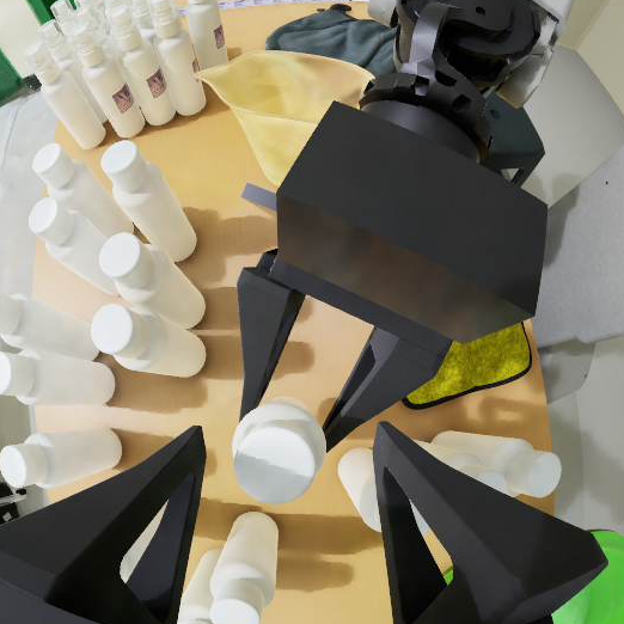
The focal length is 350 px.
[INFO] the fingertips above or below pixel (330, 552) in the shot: above
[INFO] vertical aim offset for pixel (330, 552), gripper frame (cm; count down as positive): +21
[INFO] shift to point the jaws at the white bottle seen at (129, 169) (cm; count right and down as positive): -10, -9
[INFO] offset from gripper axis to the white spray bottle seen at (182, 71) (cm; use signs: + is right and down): -11, -19
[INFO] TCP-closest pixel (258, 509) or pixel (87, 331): pixel (258, 509)
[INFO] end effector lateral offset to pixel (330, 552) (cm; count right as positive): +4
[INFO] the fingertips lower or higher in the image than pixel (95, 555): higher
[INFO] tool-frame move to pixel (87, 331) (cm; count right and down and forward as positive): -17, +4, +15
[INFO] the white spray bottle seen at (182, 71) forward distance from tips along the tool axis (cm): 26
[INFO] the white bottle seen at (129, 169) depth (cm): 19
